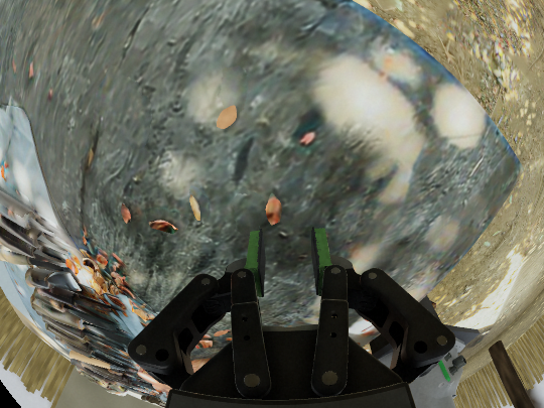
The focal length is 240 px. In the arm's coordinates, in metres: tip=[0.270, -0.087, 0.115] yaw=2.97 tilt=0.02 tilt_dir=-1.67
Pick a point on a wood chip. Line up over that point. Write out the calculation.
Wood chip: pixel (275, 217)
Where the gripper would land: (287, 215)
Gap right in the image ≈ -0.009 m
Gap up in the image ≈ 0.001 m
Image right, in the arm's axes = (cos(yaw), sin(yaw)) = (cos(2.97), sin(2.97)) = (-0.985, 0.171)
Image up, in the arm's axes = (-sin(yaw), cos(yaw)) = (-0.171, -0.985)
Move = gap right × image right + gap up × image up = -0.009 × (-0.985, 0.171) + 0.001 × (-0.171, -0.985) = (0.009, -0.003) m
Goal = tip + move = (0.270, -0.087) + (0.009, -0.003) = (0.279, -0.090) m
Length of the move = √(0.009² + (-0.003)²) = 0.009 m
Lined up before moving (within 0.02 m)? 0.009 < 0.02, so yes
